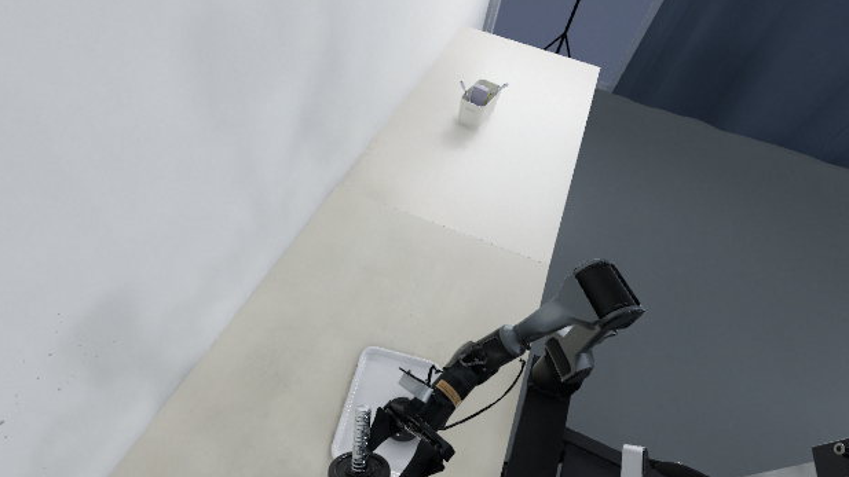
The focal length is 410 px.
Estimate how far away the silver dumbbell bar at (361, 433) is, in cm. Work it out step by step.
True size ≈ 10.2 cm
Edges: (359, 474), (363, 404)
Apparent size = √((363 − 359)² + (474 − 404)²) = 70 px
Depth = focal length × true size / apparent size = 410 × 10.2 / 70 = 59.7 cm
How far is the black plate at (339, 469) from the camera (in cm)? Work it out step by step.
True size ≈ 9.3 cm
Edges: (327, 474), (390, 474)
Apparent size = 390 − 327 = 63 px
Depth = focal length × true size / apparent size = 410 × 9.3 / 63 = 60.5 cm
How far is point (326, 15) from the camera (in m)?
0.896
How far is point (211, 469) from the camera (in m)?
0.798
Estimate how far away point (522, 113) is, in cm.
168.5
